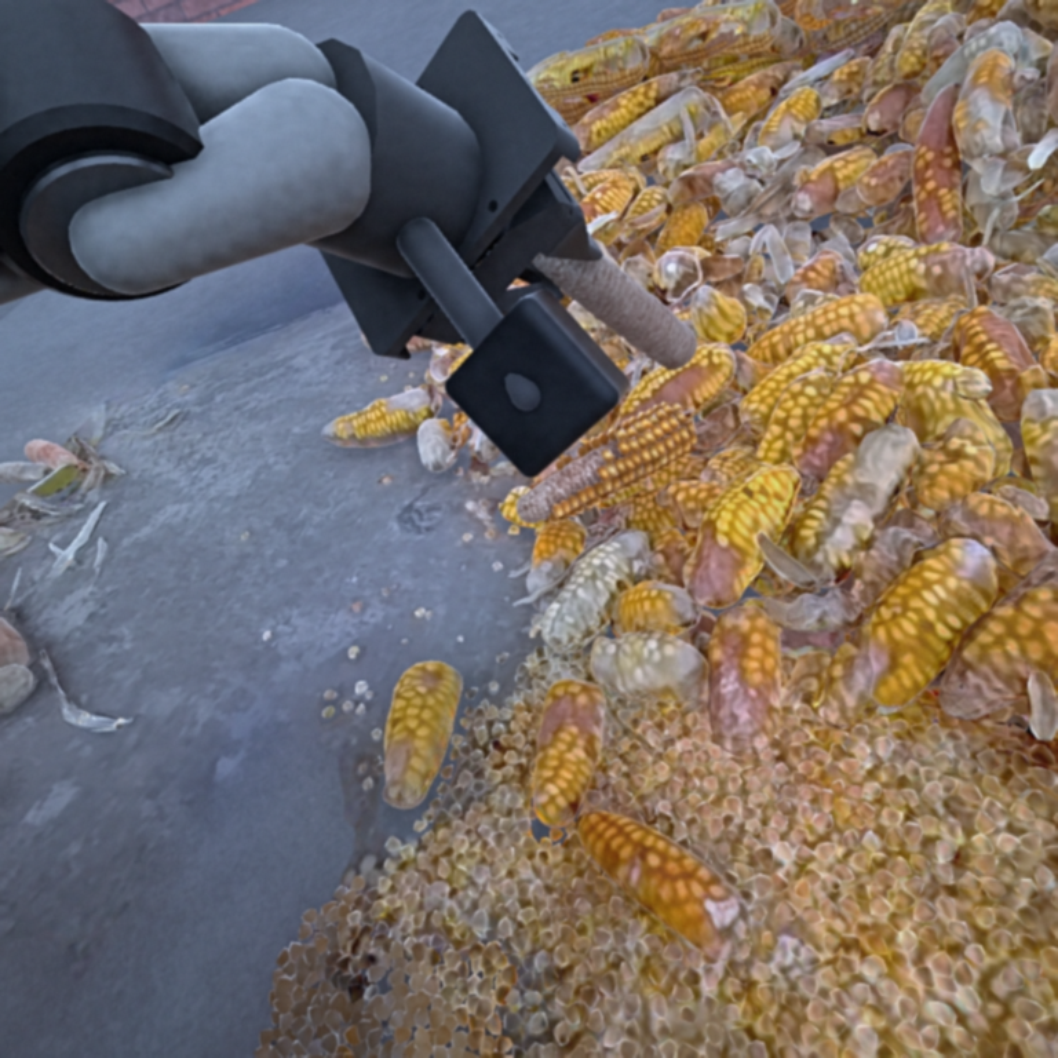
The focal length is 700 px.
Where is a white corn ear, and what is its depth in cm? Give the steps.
Location: (599, 572)
Edges: (555, 649), (632, 529)
Span in the image = √((632 − 555)² + (649 − 529)²) = 143 px
True span ≈ 8.8 cm
Depth = focal length × true span ÷ span in the image = 700 × 8.8 ÷ 143 = 43.1 cm
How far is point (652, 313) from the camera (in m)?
0.346
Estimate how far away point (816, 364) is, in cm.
40.4
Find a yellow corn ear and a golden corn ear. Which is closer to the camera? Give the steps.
Yellow corn ear: at (405, 744), depth ≈ 36.3 cm
Golden corn ear: at (915, 626), depth ≈ 29.4 cm
Compare the depths: 29.4 < 36.3
Closer to the camera: golden corn ear
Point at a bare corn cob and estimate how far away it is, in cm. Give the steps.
Location: (655, 334)
Edges: (602, 322), (635, 281)
Span in the image = √((635 − 602)² + (322 − 281)²) = 53 px
True span ≈ 2.5 cm
Depth = focal length × true span ÷ span in the image = 700 × 2.5 ÷ 53 = 33.0 cm
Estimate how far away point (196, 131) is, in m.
0.173
